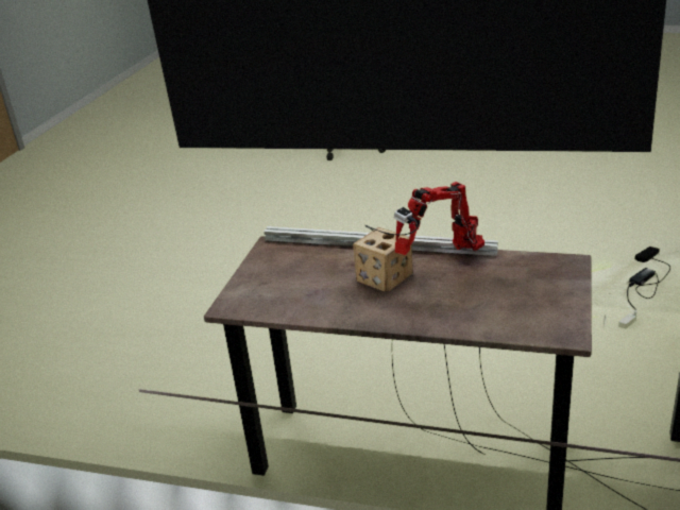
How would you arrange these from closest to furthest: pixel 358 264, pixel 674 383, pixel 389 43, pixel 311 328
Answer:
pixel 389 43, pixel 311 328, pixel 358 264, pixel 674 383

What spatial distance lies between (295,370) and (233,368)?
0.796m

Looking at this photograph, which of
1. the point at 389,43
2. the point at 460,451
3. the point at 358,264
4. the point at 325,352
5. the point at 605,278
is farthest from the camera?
the point at 605,278

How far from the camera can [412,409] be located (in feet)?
10.380

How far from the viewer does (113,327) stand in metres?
3.859

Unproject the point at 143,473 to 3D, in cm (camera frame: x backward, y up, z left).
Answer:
(-299.9, -83.1, 74.6)

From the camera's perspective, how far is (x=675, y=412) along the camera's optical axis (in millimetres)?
2831

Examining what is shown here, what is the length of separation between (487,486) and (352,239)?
3.268 ft

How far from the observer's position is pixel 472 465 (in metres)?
2.875

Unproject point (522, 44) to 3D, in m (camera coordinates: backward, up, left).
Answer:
(-1.823, 0.488, -0.422)

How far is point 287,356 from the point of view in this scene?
308.7 centimetres

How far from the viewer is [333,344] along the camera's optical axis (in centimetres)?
358.5

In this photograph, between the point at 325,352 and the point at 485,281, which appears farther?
the point at 325,352

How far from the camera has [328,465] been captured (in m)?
2.936

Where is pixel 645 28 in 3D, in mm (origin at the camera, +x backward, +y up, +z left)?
(-1736, 500, -673)

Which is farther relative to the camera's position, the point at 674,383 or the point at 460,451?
the point at 674,383

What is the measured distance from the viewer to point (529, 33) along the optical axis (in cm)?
180.7

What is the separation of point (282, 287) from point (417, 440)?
851mm

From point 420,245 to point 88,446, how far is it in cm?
155.0

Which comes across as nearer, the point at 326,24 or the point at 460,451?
the point at 326,24

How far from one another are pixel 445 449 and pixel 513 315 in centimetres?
78.7

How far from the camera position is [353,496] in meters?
2.797

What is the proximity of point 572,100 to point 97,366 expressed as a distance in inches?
100.61
